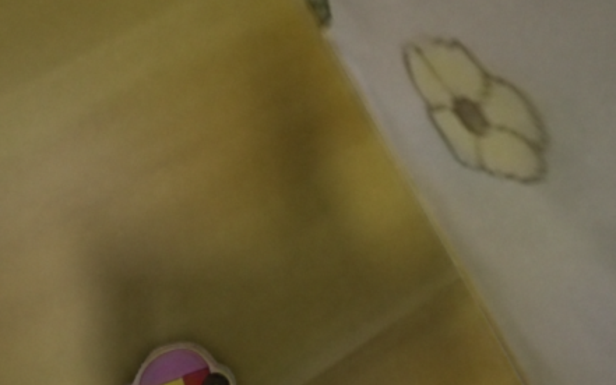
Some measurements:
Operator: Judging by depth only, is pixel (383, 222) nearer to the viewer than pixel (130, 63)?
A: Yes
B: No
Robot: B
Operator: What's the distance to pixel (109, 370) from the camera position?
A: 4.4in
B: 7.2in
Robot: B
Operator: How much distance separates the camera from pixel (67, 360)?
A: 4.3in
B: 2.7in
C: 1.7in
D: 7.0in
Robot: D
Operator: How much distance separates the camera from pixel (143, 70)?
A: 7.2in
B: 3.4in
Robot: A
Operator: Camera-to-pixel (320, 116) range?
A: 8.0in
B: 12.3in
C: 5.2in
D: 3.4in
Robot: A
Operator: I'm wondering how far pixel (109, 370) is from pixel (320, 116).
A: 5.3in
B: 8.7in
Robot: A
